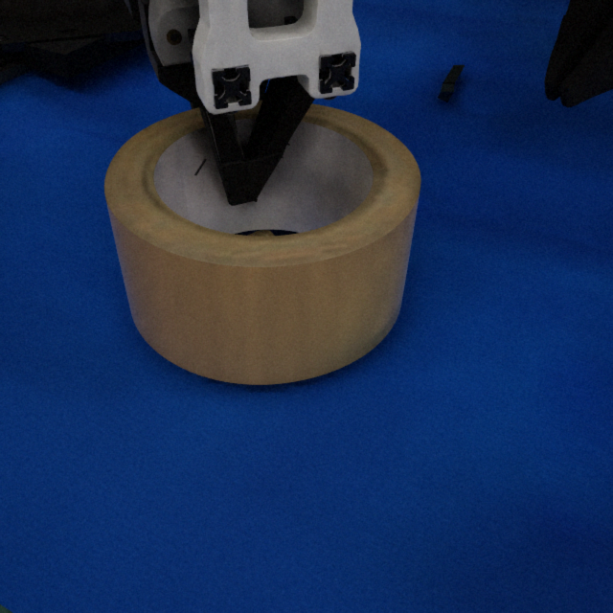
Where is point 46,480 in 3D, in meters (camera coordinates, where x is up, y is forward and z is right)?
(-0.054, 0.199, -0.080)

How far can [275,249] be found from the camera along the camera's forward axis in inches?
7.49

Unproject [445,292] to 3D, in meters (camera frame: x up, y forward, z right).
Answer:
(0.006, 0.265, 0.057)

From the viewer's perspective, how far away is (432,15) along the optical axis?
53.1cm

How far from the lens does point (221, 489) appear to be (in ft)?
0.644

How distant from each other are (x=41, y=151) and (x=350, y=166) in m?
0.202

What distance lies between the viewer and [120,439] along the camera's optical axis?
8.31 inches

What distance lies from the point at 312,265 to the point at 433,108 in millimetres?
248

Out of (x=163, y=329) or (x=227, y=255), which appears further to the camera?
(x=163, y=329)

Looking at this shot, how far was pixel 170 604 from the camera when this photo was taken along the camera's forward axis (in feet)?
0.559

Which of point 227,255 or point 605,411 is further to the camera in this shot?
point 605,411

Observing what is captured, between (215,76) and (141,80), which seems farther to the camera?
(141,80)

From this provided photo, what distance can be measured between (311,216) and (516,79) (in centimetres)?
23.5

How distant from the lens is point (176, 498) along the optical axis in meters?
0.194

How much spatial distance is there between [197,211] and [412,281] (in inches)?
3.68

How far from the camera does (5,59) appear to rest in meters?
0.416

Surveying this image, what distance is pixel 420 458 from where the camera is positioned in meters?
0.204
